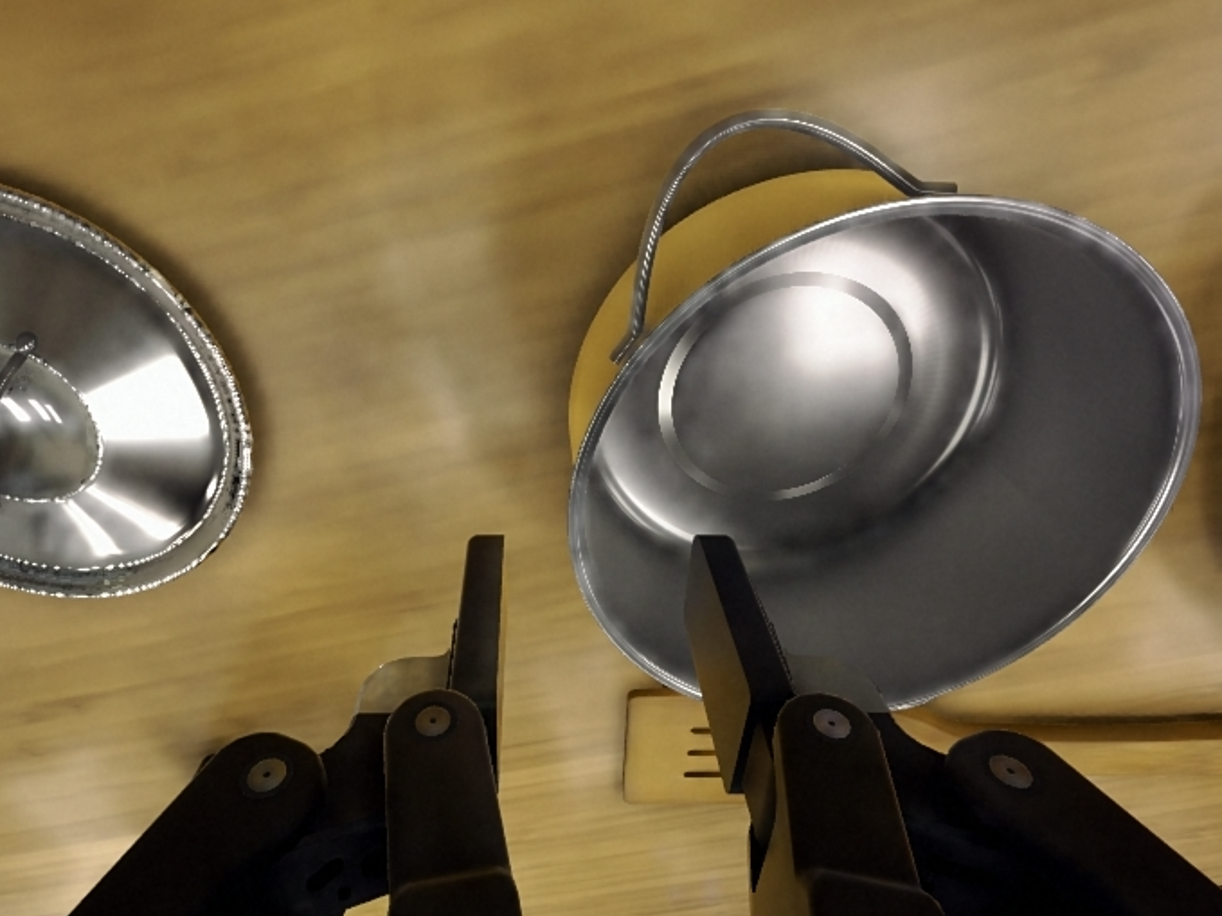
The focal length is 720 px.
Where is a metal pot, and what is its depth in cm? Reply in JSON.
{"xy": [931, 380], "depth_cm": 18.7}
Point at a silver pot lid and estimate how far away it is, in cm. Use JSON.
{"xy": [81, 472], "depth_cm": 19.1}
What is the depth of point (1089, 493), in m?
0.16
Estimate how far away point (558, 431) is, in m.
0.19
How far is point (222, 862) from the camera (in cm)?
7.2
